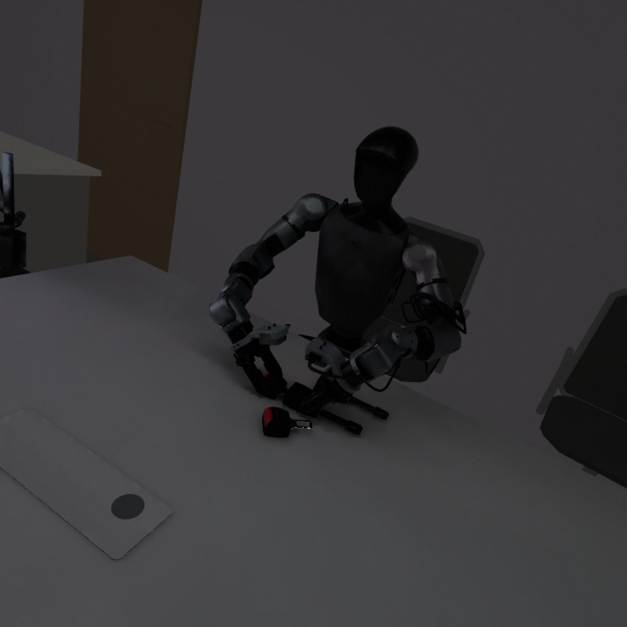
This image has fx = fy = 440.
### Please identify which of the white rectangular panel at (100,509) and the black seat belt extender at (276,389) is nearest the camera.
white rectangular panel

### Please identify which of the black seat belt buckle at (300,393) and point (29,493) is nearest the camera.
point (29,493)

### Please identify which of point (416,288) and point (324,279) is nearest the camera.
point (416,288)

### Please identify which of point (516,593) and point (249,347) is nearest the camera.
point (516,593)

